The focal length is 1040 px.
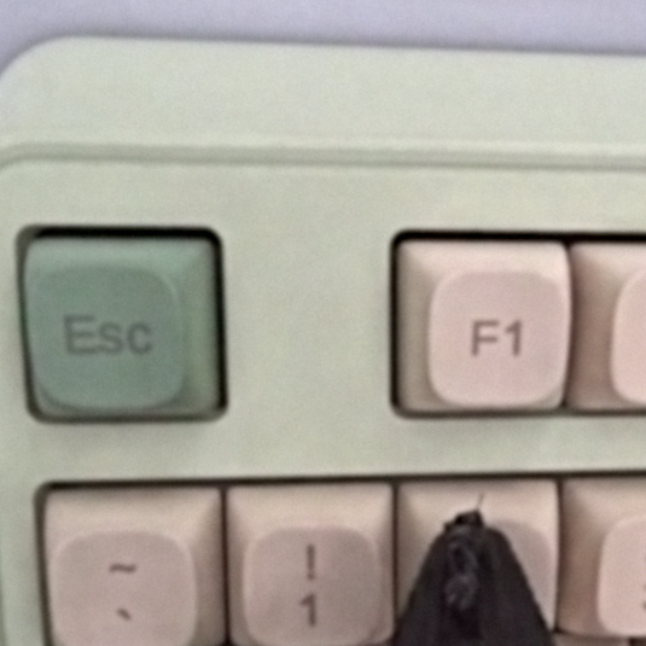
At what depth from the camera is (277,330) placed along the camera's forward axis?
4.46 inches

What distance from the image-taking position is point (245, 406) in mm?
114

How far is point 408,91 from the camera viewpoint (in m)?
0.127

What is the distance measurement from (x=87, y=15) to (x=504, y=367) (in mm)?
74

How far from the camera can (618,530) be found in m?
0.107

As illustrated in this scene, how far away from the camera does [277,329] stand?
0.113 meters

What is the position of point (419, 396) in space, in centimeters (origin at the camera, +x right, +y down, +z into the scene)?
(1.0, 0.8, 10.9)

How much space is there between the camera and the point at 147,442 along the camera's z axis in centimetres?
11.4

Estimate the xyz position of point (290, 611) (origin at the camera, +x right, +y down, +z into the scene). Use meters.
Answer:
(-0.003, 0.030, 0.109)

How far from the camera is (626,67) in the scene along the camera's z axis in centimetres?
13.8

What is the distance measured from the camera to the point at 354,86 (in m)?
0.128

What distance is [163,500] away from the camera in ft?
0.370

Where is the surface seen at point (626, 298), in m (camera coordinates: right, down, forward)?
(0.031, -0.002, 0.103)
